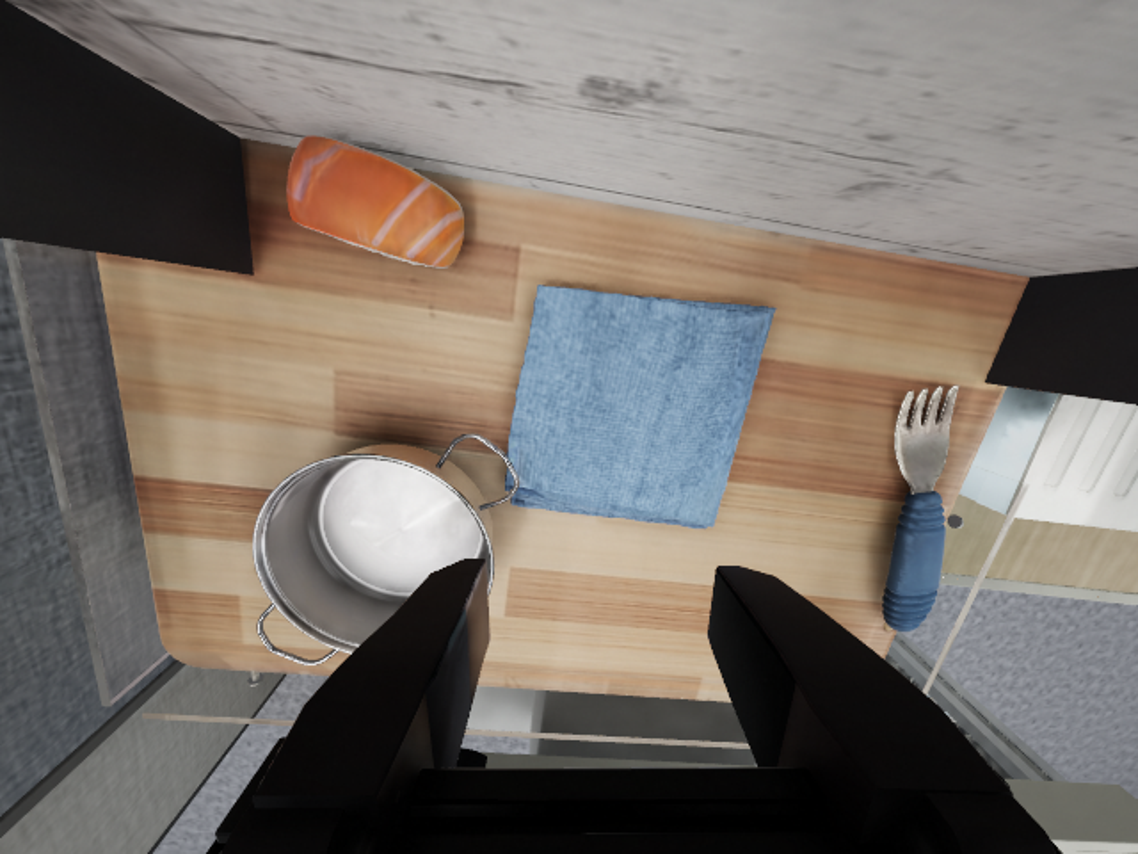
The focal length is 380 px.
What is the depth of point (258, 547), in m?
0.156
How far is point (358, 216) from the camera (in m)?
0.126
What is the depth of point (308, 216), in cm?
12.8
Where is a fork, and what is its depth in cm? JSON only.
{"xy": [923, 516], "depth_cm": 18.3}
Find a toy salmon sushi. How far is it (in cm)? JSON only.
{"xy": [409, 203], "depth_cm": 13.0}
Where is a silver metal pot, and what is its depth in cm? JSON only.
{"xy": [326, 575], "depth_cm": 18.6}
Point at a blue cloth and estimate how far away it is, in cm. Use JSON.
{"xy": [664, 399], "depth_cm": 17.0}
